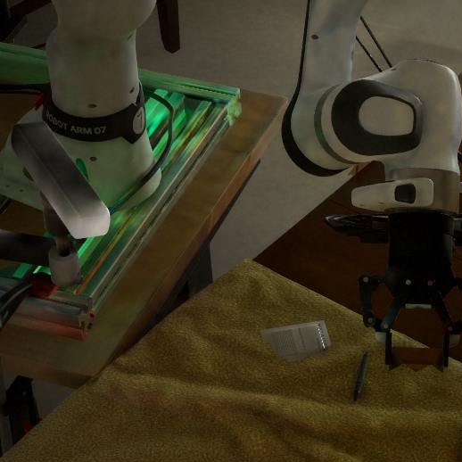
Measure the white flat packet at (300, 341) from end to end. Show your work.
Actual span ≈ 7.1 cm
Edge pixels: (272, 346), (328, 337)
Span in pixels = √((328 - 272)² + (346 - 337)²) = 57 px
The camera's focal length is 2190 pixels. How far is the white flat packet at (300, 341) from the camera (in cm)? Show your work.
Depth = focal length × actual span / span in pixels = 2190 × 7.1 / 57 = 272.8 cm
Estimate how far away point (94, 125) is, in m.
2.716
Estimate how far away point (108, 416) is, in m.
2.565
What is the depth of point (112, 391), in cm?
260.0
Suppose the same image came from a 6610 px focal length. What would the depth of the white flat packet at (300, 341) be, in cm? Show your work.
Depth = focal length × actual span / span in pixels = 6610 × 7.1 / 57 = 823.4 cm
